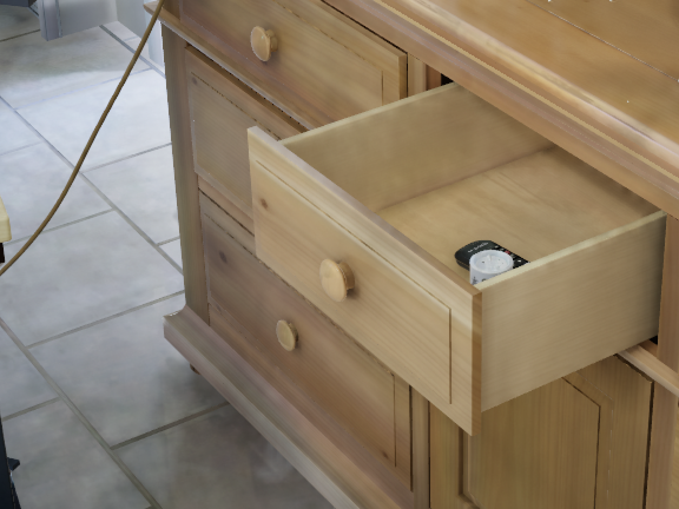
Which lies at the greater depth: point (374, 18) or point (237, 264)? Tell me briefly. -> Point (237, 264) is further away.
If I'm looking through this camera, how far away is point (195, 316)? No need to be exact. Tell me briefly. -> It's roughly 2.8 metres from the lens.
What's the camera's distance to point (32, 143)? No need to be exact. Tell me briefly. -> Looks like 3.5 metres.
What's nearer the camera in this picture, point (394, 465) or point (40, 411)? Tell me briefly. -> Looks like point (394, 465).
